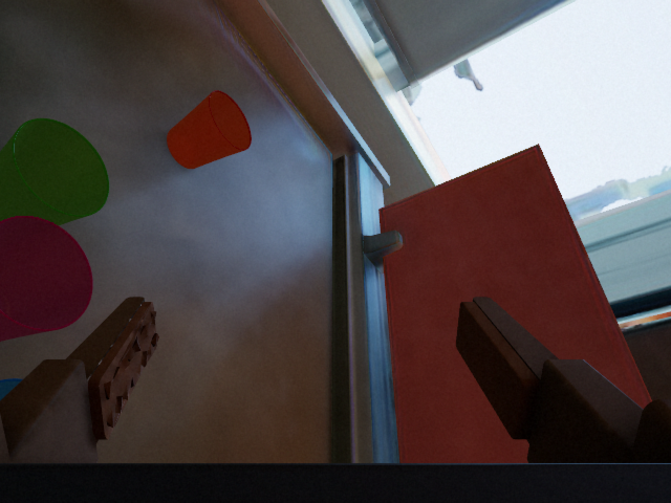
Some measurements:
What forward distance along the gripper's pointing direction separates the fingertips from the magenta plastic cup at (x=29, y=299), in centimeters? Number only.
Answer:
24.3
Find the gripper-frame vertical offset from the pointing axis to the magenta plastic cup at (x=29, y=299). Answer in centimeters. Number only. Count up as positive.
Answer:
-10.0
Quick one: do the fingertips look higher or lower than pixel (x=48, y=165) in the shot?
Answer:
lower
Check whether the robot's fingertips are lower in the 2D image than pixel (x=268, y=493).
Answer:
no
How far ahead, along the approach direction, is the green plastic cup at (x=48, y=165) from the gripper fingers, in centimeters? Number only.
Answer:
30.9
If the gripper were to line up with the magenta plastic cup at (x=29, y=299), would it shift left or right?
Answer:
left
